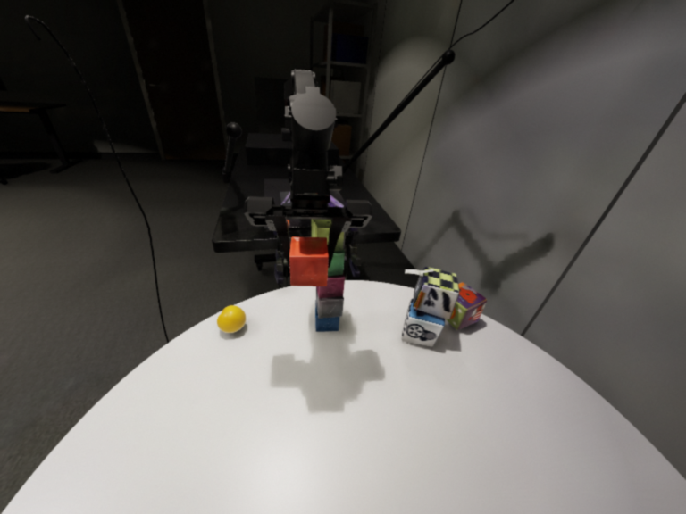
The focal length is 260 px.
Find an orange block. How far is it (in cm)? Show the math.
Pixel: (301, 252)
Opposite edges: (309, 237), (309, 286)
Span in pixels = 286 − 237 = 49 px
Real span ≈ 7.4 cm
Depth = focal length × real span / span in pixels = 260 × 7.4 / 49 = 39.3 cm
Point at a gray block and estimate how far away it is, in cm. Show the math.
Pixel: (329, 307)
Opposite edges: (316, 303), (343, 303)
Span in pixels = 343 − 316 = 27 px
Real span ≈ 6.2 cm
Depth = focal length × real span / span in pixels = 260 × 6.2 / 27 = 59.7 cm
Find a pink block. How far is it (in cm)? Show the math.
Pixel: (324, 292)
Opposite edges: (317, 288), (344, 283)
Span in pixels = √((344 − 317)² + (288 − 283)²) = 27 px
Real span ≈ 5.8 cm
Depth = focal length × real span / span in pixels = 260 × 5.8 / 27 = 55.9 cm
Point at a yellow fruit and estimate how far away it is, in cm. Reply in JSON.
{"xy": [229, 323], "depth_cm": 56.3}
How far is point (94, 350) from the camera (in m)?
1.35
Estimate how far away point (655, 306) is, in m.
0.79
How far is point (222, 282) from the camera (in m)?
1.86
